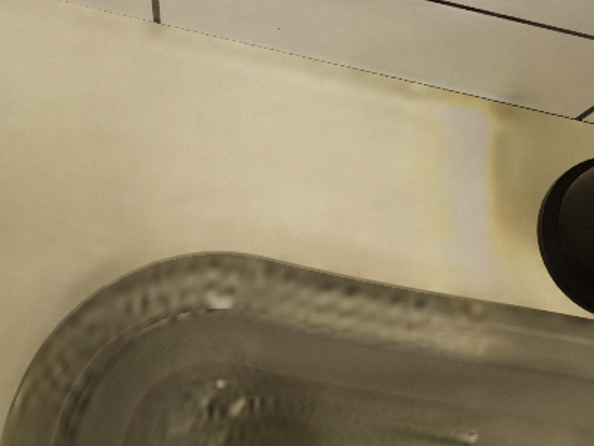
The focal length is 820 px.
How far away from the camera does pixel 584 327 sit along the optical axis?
0.17 m

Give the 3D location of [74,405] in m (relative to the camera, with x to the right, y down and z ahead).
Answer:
(-0.042, 0.034, 0.156)

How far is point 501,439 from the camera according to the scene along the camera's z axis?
228 mm

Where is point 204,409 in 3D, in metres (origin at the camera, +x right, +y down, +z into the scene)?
(-0.025, 0.051, 0.223)

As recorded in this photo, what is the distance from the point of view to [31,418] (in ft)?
0.50

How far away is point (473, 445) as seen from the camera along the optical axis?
0.750 ft

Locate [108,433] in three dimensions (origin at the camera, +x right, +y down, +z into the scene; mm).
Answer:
(-42, 47, 185)

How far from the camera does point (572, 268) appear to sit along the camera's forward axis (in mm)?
173

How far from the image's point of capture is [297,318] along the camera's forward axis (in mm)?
165

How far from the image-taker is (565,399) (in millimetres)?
191

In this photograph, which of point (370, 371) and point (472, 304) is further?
point (370, 371)

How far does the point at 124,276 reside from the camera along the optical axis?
163mm

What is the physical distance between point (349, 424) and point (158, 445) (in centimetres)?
5.1

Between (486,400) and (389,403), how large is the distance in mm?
27

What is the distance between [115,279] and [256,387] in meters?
0.07

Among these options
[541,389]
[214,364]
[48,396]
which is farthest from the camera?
[214,364]

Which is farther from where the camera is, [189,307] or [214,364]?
[214,364]

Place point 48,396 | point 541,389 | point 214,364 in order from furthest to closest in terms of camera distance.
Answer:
point 214,364 > point 541,389 > point 48,396

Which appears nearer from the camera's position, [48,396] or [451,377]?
[48,396]

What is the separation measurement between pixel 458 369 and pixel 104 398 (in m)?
0.07

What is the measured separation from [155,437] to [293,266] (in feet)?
0.25

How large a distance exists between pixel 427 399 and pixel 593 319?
2.21 inches

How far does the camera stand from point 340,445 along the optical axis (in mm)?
227
